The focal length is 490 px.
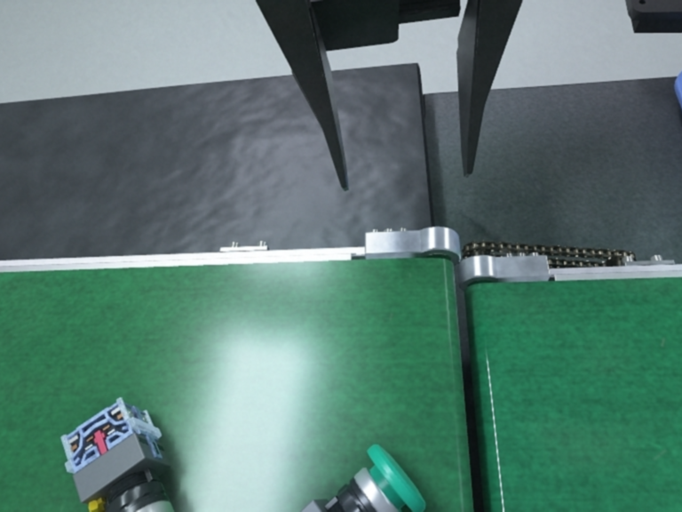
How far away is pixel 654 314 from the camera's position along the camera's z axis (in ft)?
1.081

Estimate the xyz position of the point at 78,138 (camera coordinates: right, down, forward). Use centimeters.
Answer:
(-26.9, -12.1, 52.1)

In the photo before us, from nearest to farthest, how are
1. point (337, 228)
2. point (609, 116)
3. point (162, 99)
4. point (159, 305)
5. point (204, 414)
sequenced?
1. point (204, 414)
2. point (159, 305)
3. point (337, 228)
4. point (609, 116)
5. point (162, 99)

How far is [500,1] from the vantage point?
19.7 cm

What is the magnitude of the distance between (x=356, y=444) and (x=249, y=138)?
321 millimetres

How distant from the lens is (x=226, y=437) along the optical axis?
29.0 centimetres

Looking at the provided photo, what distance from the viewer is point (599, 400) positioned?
30.9 centimetres

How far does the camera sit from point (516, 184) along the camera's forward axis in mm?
473

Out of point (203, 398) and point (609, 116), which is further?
point (609, 116)

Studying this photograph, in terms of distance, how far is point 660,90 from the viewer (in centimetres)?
50.2

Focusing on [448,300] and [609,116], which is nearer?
[448,300]

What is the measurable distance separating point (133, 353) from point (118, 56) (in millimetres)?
1839

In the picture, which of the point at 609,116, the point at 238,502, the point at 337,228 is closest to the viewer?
the point at 238,502

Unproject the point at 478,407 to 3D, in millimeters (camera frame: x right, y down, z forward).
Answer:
(92, 101, 325)

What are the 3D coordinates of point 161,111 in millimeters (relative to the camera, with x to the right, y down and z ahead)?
(-187, -150, 524)

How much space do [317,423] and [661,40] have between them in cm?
179.5

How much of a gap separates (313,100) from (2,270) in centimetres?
28.6

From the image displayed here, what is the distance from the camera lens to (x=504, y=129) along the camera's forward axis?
506 millimetres

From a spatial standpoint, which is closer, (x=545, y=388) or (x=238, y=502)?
(x=238, y=502)

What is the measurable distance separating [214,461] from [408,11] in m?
0.269

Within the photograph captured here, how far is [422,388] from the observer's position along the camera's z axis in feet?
0.941

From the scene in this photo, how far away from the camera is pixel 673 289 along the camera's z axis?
1.101ft

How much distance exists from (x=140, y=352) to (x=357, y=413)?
5.75 inches
